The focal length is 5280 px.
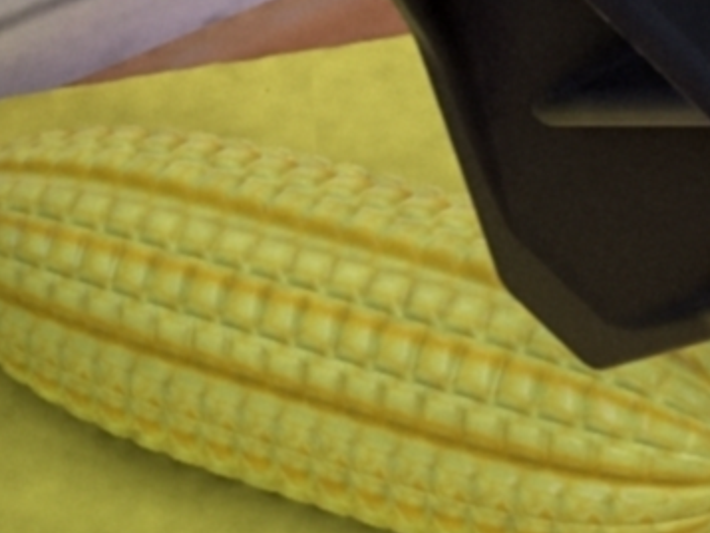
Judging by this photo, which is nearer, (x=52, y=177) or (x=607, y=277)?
(x=607, y=277)

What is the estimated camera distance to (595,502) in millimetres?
492

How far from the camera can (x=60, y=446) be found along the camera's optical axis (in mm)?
537

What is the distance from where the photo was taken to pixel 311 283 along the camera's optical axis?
0.506m

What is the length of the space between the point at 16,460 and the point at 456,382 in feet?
0.200

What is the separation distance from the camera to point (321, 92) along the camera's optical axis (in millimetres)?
564

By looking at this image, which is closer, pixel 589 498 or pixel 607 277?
pixel 607 277

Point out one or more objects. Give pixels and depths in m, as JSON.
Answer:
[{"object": "yellow corn cob", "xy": [464, 414], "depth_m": 0.495}]

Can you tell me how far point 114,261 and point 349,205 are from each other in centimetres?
2.5

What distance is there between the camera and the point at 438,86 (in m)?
0.418

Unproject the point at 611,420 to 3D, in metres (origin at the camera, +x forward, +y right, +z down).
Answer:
(0.489, 0.024, 0.014)

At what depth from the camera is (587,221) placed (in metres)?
0.424

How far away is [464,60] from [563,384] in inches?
3.19

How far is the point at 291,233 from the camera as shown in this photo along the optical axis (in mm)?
511

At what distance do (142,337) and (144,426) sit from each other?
11mm

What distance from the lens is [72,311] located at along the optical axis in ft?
1.706

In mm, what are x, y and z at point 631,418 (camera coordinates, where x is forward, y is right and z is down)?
(489, 26, 14)

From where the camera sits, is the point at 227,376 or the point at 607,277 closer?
the point at 607,277
